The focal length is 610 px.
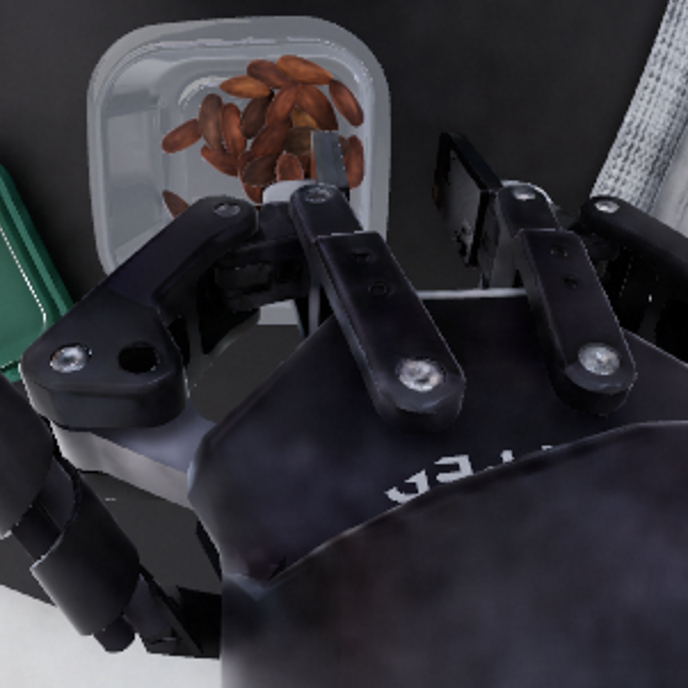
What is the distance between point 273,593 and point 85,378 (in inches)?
1.65

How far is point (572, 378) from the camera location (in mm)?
77

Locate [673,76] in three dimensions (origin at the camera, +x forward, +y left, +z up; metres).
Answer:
(0.172, -0.115, 0.085)

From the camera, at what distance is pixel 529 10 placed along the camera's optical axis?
16.8cm

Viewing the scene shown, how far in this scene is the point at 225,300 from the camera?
0.396 ft

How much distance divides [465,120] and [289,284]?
3.91 inches

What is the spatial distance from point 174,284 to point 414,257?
0.123m

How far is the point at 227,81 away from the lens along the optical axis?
174 mm

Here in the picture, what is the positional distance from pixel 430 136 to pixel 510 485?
0.541 ft

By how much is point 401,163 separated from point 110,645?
0.548 ft

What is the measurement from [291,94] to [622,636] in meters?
0.173

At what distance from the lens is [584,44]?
0.172 meters

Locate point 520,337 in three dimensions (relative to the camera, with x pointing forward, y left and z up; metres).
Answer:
(0.092, -0.027, 0.000)

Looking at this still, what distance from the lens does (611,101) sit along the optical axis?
180mm

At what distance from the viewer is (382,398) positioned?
0.075 m

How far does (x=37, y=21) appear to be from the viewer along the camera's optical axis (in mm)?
173

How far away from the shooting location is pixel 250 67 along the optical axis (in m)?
0.171

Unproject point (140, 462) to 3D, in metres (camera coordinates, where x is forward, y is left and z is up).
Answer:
(0.080, 0.028, -0.017)
